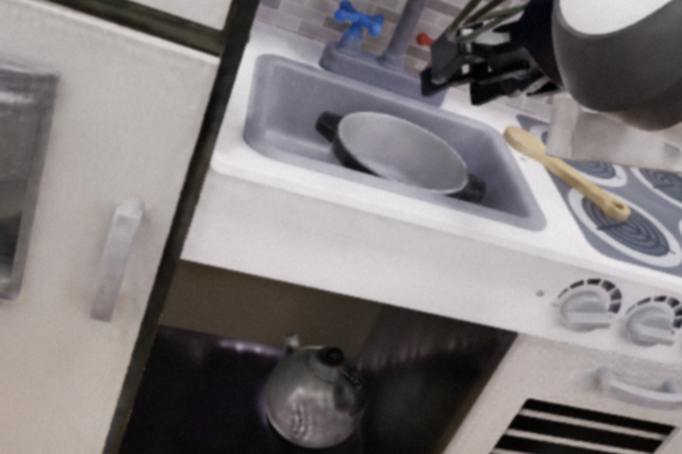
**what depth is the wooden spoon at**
Roughly 25 inches.

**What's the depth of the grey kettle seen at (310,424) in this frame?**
It's roughly 30 inches from the lens.

